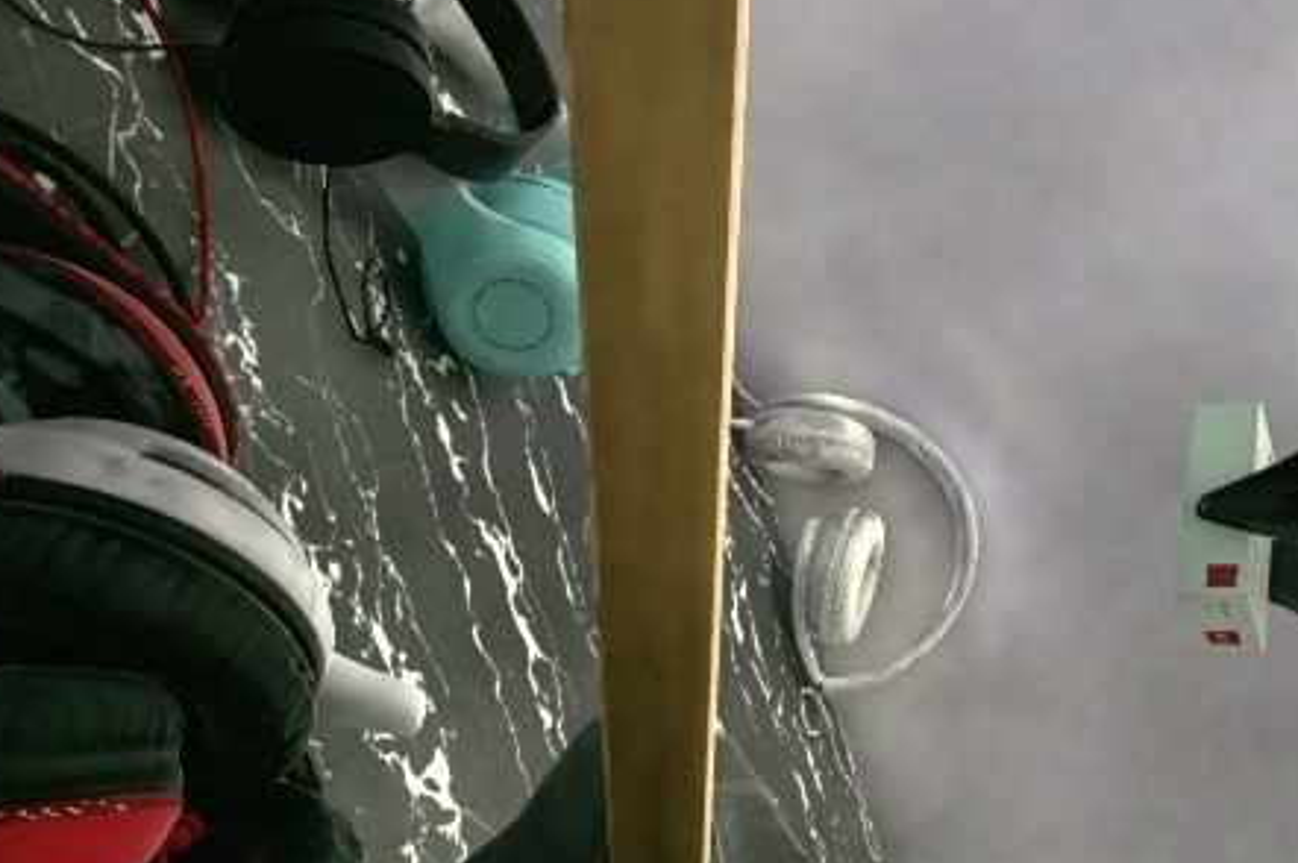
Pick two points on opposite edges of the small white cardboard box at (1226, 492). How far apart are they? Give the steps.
Physical size ≈ 12.6 cm
Opposite edges: (1218, 651), (1232, 402)
Size in pixels = √((1232 − 1218)² + (651 − 402)²) = 249 px
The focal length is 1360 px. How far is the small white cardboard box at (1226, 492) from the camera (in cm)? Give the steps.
Distance from the camera = focal length × physical size ÷ size in pixels = 1360 × 12.6 ÷ 249 = 68.8 cm
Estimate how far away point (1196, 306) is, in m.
0.864
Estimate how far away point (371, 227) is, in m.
0.550
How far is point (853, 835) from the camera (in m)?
0.894
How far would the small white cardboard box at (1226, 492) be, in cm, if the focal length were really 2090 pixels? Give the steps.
Distance from the camera = focal length × physical size ÷ size in pixels = 2090 × 12.6 ÷ 249 = 105.8 cm
